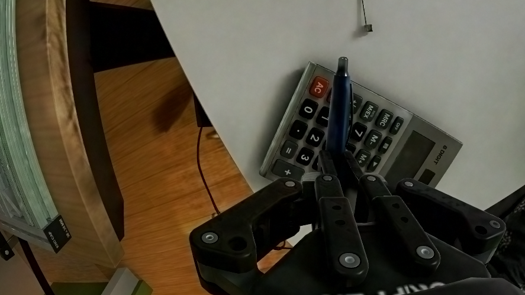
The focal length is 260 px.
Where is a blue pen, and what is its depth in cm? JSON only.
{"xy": [340, 137], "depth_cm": 15.7}
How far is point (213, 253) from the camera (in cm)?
7.5
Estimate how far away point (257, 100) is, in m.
0.205
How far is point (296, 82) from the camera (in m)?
0.200
